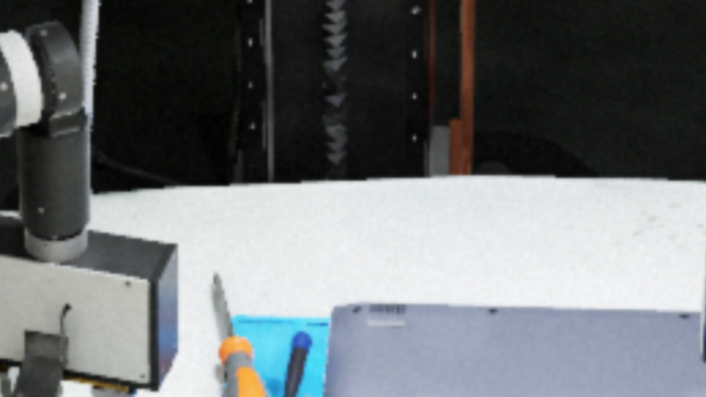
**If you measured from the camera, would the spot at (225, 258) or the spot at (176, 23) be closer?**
The spot at (225, 258)

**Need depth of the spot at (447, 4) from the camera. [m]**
5.35 m

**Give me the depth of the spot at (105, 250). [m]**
3.73 m

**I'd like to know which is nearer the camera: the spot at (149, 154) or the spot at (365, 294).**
The spot at (365, 294)

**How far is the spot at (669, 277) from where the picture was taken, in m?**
3.99 m

